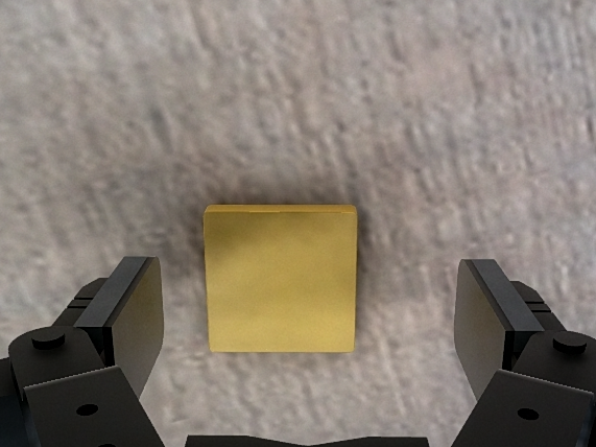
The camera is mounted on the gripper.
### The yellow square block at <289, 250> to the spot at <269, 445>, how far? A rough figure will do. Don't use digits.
eight centimetres

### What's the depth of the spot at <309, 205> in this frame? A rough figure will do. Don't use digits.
seventeen centimetres

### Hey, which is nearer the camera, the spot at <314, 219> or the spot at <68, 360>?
the spot at <68, 360>

